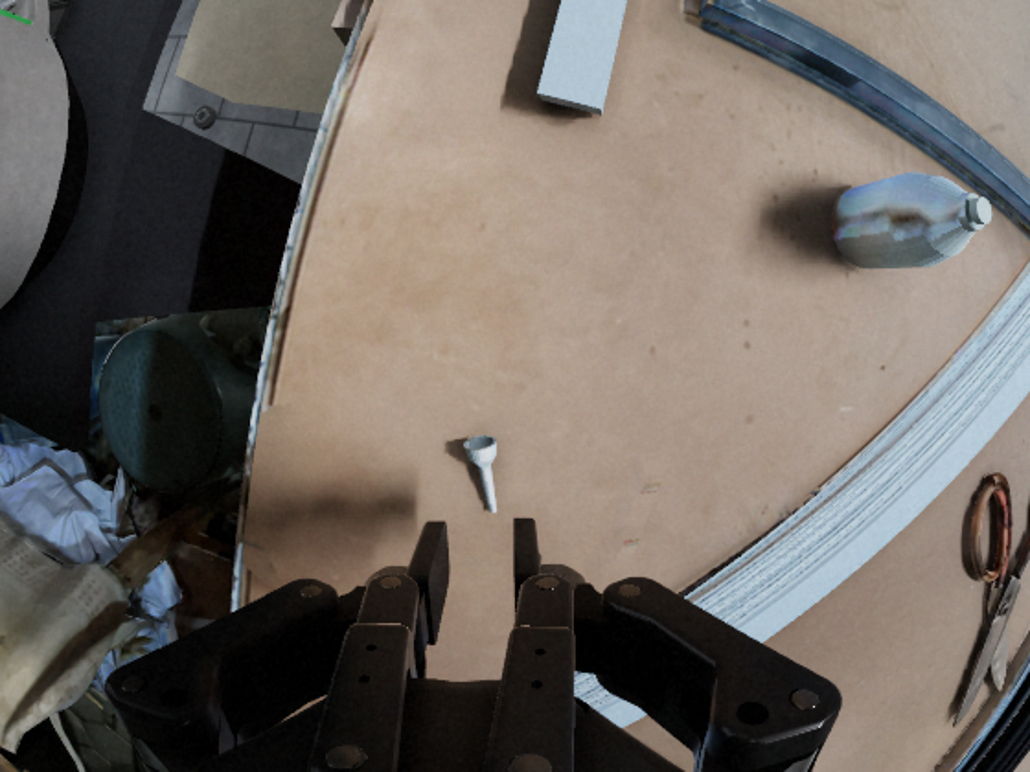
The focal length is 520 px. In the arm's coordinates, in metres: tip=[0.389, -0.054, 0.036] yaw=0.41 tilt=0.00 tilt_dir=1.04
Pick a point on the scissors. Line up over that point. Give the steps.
Scissors: at (990, 657)
Spot straight below the gripper: (486, 497)
Gap right in the image: about 0.348 m
Gap up in the image: about -0.163 m
Image right, in the arm's axes = (cos(yaw), sin(yaw)) = (cos(0.41), sin(0.41)) = (0.917, 0.399)
Image up, in the arm's axes = (-sin(yaw), cos(yaw)) = (-0.399, 0.917)
Move = gap right * image right + gap up * image up = 0.348 * (0.917, 0.399) + (-0.163) * (-0.399, 0.917) = (0.384, -0.011) m
New position = tip + move = (0.389, -0.054) + (0.384, -0.011) = (0.773, -0.065) m
Length of the move = sqrt(0.384^2 + (-0.011)^2) = 0.384 m
Already lined up (within 0.02 m)? 0.384 >= 0.02, so no
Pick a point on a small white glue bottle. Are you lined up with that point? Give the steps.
Small white glue bottle: at (889, 227)
Spot straight below the gripper: (486, 497)
Gap right in the image: about 0.152 m
Gap up in the image: about 0.104 m
Image right, in the arm's axes = (cos(yaw), sin(yaw)) = (cos(0.41), sin(0.41)) = (0.917, 0.399)
Image up, in the arm's axes = (-sin(yaw), cos(yaw)) = (-0.399, 0.917)
Move = gap right * image right + gap up * image up = 0.152 * (0.917, 0.399) + 0.104 * (-0.399, 0.917) = (0.098, 0.156) m
New position = tip + move = (0.389, -0.054) + (0.098, 0.156) = (0.487, 0.102) m
Length of the move = sqrt(0.098^2 + 0.156^2) = 0.184 m
Lined up (within 0.02 m)? 0.184 >= 0.02, so no
